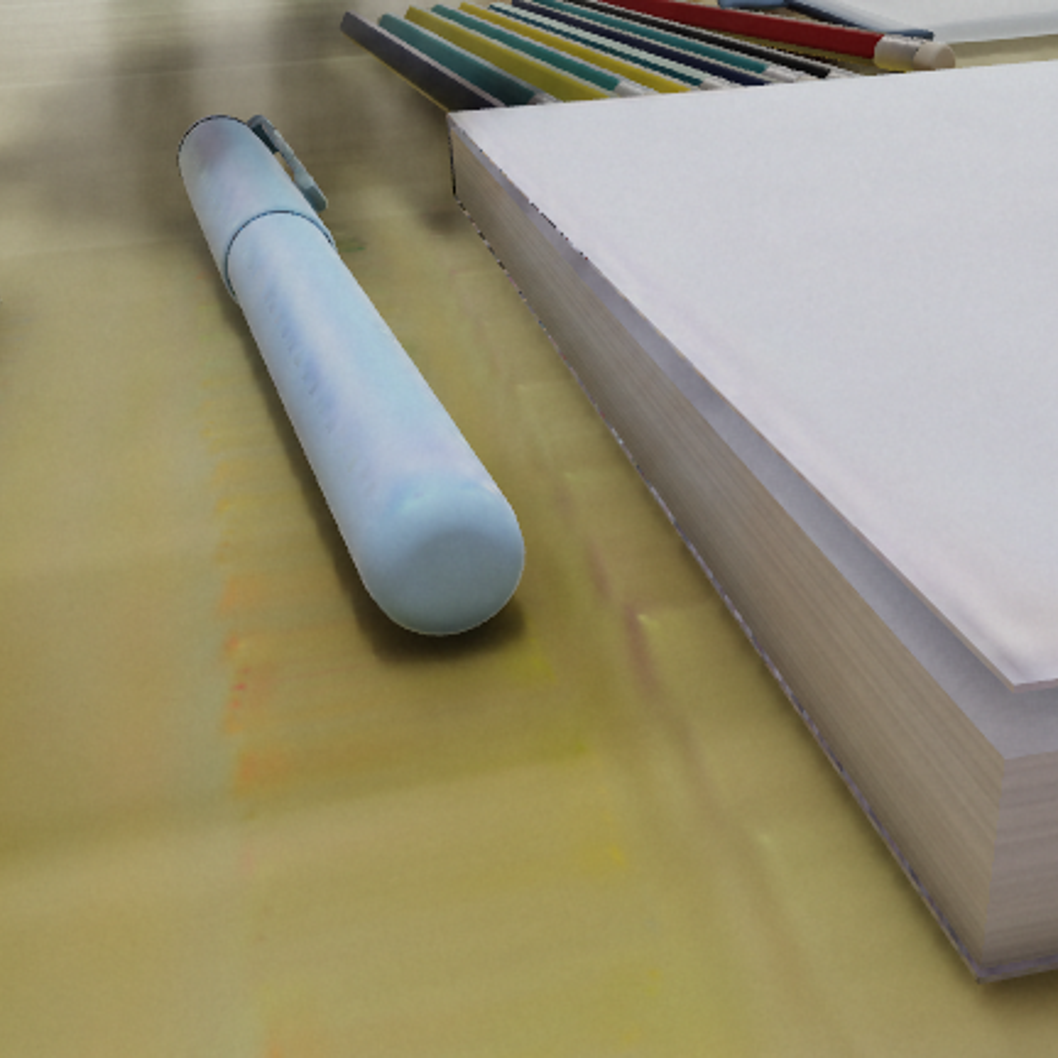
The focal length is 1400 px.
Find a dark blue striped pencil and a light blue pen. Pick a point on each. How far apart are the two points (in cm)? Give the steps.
Dark blue striped pencil: pixel (388, 50), depth ~ 33.7 cm
Light blue pen: pixel (397, 542), depth ~ 9.4 cm
Difference in the image plane ~ 11.9 cm
Depth difference = 33.7 - 9.4 = 24.3 cm
Distance = sqrt(difference in the image plane**2 + depth difference**2) = sqrt(11.9**2 + 24.3**2) = 27.1 cm
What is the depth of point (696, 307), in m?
0.115
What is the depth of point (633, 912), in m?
0.074
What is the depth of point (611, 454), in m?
0.128
